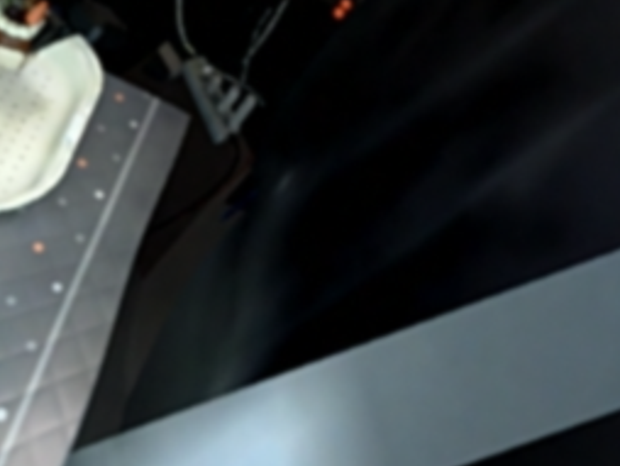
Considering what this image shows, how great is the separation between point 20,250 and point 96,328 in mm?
107

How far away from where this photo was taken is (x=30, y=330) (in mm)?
522

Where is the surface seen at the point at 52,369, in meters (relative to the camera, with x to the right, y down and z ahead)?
(-0.231, 0.123, 0.519)

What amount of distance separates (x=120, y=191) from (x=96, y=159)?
1.94 inches

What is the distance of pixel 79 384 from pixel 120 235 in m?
0.17

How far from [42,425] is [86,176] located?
272 mm

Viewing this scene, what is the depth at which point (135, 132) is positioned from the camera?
0.72m

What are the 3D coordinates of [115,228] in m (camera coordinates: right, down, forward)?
(-0.213, -0.005, 0.632)

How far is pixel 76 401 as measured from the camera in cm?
52.0

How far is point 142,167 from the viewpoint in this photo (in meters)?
0.70

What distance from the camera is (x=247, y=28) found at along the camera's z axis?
968mm

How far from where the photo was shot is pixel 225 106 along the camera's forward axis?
1.24 m

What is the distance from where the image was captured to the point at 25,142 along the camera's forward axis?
0.61 metres

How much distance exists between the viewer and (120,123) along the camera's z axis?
0.71 m
